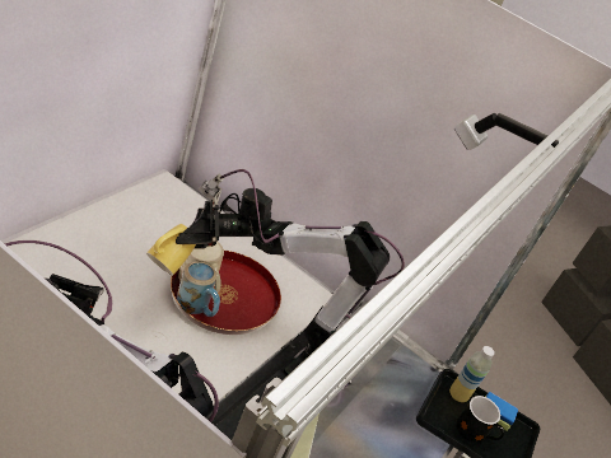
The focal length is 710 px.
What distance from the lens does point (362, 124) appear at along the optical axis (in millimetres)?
1870

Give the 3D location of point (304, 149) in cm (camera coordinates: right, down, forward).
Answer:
(-0.1, -22.7, 201.9)

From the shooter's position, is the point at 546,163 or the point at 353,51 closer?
the point at 546,163

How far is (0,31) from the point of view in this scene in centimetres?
149.7

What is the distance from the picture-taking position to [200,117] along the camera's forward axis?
2214 millimetres

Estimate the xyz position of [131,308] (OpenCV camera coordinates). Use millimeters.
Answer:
(-442, 203, 1825)

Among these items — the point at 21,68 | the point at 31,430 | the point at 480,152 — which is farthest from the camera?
the point at 480,152

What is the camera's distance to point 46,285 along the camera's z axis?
1.962ft

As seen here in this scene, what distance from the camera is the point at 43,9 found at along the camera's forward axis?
1552 millimetres

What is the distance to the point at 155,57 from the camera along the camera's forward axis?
6.375 ft

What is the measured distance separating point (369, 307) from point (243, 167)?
1641mm

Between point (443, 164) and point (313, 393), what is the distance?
1.35 metres

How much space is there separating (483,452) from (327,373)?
1419 millimetres

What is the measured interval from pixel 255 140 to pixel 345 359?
1.63m

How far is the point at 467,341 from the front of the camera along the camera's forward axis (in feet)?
6.42

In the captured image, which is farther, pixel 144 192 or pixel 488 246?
pixel 144 192

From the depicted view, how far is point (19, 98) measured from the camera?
1.65 metres
